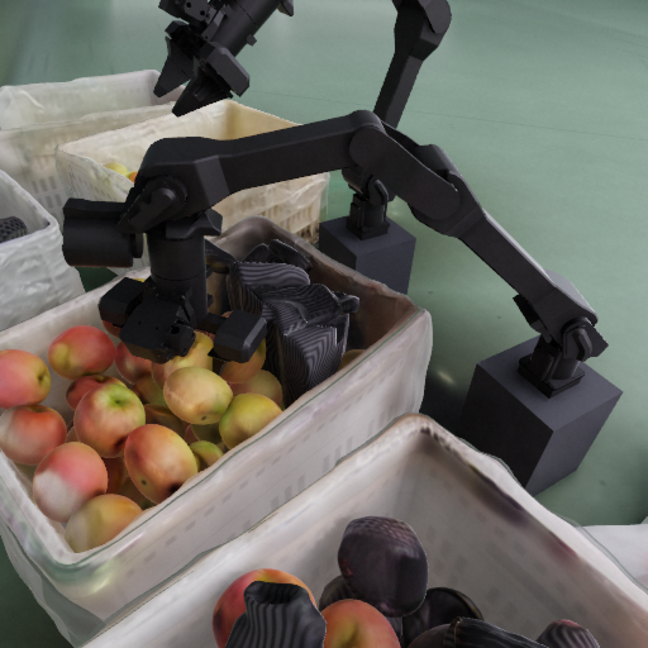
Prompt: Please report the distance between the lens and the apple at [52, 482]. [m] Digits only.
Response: 0.472

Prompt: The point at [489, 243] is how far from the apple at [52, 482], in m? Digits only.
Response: 0.489

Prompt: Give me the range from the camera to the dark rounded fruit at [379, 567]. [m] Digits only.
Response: 0.460

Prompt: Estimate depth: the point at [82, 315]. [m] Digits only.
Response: 0.675

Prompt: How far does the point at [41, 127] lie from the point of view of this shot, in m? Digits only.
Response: 1.172

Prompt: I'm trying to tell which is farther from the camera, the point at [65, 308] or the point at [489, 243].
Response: point at [65, 308]

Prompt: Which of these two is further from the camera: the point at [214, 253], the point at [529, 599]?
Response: point at [214, 253]

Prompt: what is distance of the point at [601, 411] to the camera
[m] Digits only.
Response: 0.708

